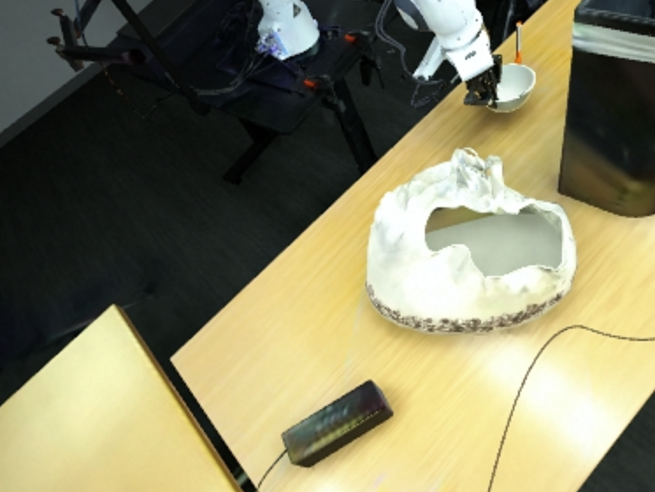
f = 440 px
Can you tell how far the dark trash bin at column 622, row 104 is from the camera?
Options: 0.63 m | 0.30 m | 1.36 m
0.63 m
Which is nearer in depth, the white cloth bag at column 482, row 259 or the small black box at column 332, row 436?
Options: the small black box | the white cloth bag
the small black box
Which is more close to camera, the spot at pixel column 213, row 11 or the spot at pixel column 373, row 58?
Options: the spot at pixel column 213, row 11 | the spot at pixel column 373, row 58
the spot at pixel column 373, row 58
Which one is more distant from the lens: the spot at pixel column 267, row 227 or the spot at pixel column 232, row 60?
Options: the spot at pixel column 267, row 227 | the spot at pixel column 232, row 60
the spot at pixel column 267, row 227
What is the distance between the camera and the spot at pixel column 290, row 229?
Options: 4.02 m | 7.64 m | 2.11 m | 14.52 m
2.11 m
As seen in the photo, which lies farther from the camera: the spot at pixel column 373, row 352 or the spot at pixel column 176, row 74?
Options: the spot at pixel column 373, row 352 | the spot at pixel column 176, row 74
the spot at pixel column 176, row 74
